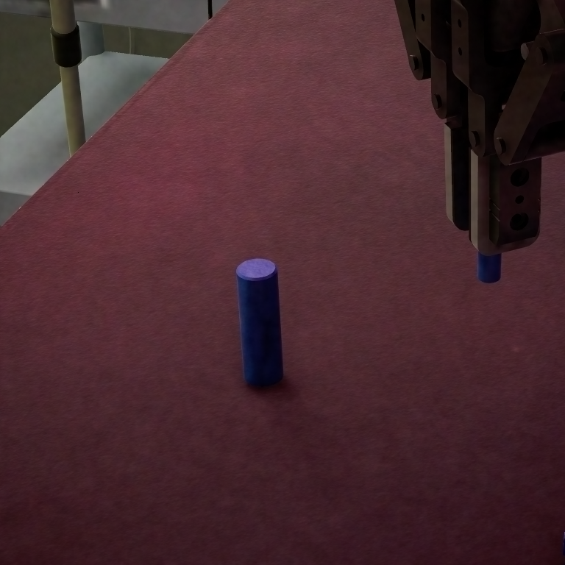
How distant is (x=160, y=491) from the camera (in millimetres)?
652

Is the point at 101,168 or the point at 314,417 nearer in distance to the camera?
the point at 314,417

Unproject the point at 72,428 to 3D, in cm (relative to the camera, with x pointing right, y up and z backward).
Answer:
(-7.8, -5.4, -68.7)

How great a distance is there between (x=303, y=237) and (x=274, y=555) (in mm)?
213

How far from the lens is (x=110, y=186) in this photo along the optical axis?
84.9cm

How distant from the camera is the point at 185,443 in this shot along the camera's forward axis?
676 mm

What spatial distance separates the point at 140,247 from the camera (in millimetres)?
800

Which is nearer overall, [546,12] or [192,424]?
[546,12]

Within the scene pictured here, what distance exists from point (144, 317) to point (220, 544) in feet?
0.494

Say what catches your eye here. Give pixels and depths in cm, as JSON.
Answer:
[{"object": "blue cylinder", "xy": [258, 338], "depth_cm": 69.1}]

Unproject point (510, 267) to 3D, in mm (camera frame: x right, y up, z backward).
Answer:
(95, 6, -770)

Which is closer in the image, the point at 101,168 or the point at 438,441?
the point at 438,441

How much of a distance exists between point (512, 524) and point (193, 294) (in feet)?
0.641

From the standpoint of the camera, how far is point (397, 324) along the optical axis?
73.8 centimetres

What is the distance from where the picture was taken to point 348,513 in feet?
2.088

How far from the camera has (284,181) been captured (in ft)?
2.773

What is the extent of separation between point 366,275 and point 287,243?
0.146ft

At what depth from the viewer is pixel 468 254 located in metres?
0.781
